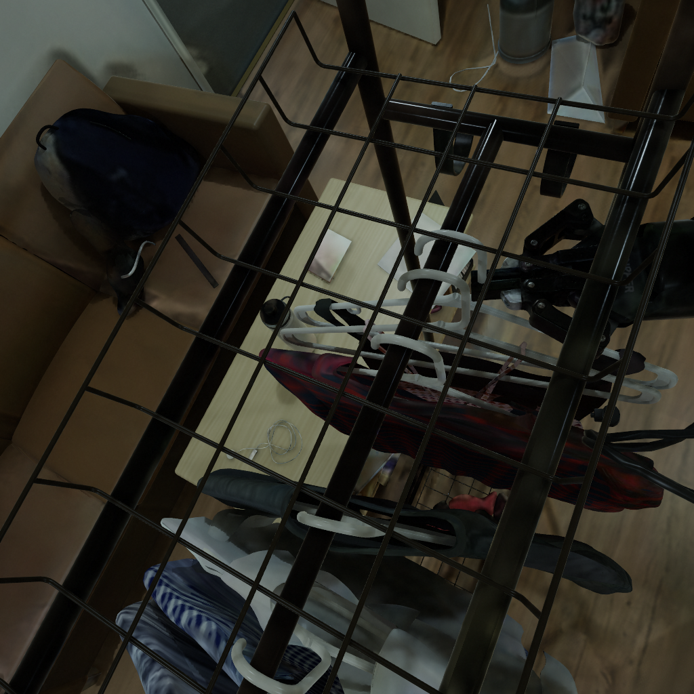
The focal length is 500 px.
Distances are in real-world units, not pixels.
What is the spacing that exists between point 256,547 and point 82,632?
1.397m

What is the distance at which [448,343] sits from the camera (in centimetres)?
184.6

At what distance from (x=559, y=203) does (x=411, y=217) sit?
2.447ft

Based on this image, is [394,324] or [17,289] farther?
[17,289]

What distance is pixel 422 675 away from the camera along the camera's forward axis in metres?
0.385

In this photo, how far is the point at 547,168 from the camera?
16.31 inches

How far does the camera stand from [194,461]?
1445mm

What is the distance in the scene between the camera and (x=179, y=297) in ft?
5.475

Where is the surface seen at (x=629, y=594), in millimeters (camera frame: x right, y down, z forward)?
(825, 724, 1457)

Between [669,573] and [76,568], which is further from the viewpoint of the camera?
[669,573]

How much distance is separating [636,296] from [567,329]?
0.055m

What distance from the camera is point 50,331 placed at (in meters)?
1.709

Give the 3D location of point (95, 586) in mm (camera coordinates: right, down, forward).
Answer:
(-777, 739, 1538)

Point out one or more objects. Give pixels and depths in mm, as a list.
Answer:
- clothes rack (629, 196): 276 mm
- backpack (145, 184): 1620 mm

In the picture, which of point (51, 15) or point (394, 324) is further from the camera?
point (51, 15)

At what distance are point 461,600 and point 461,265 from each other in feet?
3.008

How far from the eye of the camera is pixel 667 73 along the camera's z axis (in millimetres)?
286

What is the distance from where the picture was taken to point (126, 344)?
1652mm
